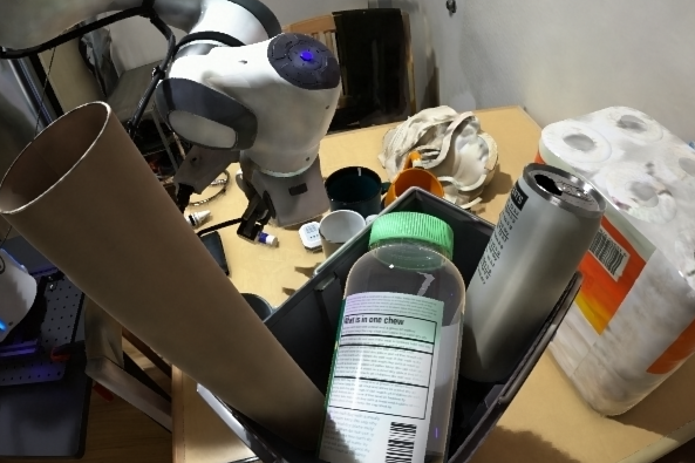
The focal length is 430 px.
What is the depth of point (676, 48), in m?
0.511
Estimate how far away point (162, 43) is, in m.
1.931
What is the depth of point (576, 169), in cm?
43.2
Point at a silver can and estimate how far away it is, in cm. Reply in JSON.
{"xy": [539, 258], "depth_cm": 22.4}
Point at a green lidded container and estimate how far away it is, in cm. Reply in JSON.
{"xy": [387, 300], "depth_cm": 24.5}
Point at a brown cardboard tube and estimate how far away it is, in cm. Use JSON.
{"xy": [111, 209], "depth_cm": 10.5}
